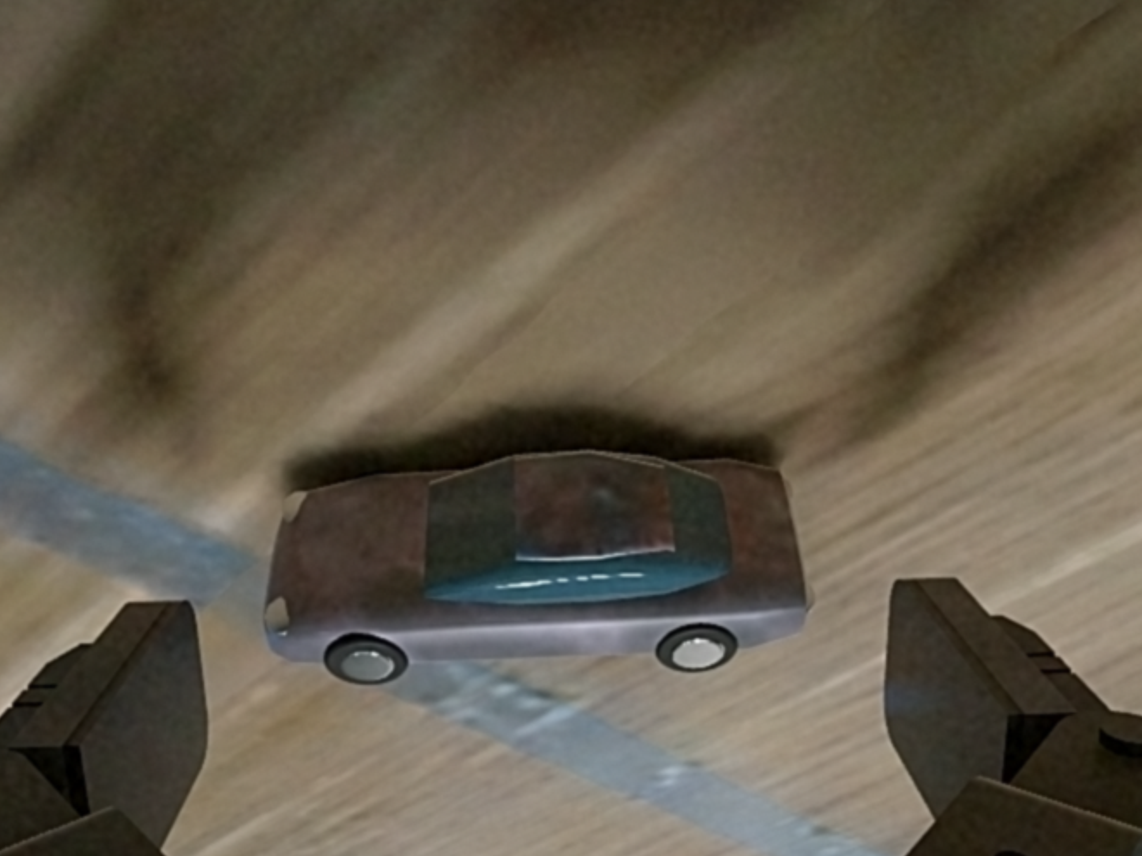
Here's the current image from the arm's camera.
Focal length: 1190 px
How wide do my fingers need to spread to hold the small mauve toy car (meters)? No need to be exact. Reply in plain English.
It's about 0.03 m across.
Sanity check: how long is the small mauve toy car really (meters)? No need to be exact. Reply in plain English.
Around 0.07 m long.
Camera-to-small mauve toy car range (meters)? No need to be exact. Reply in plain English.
0.16 m from the camera.
